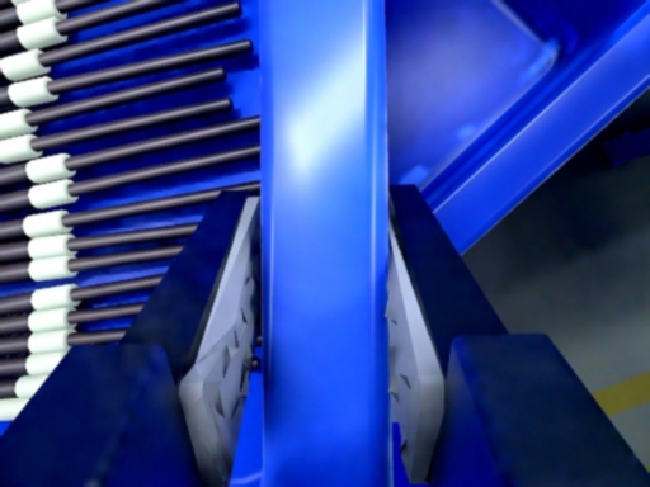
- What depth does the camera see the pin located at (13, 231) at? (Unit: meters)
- 0.099 m
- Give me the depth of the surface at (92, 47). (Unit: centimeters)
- 9.6 cm
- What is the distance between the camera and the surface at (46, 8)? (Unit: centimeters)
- 9.7 cm
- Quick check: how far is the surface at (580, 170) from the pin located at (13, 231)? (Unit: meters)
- 0.992 m
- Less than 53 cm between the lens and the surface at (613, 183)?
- no
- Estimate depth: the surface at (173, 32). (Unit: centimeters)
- 9.4 cm
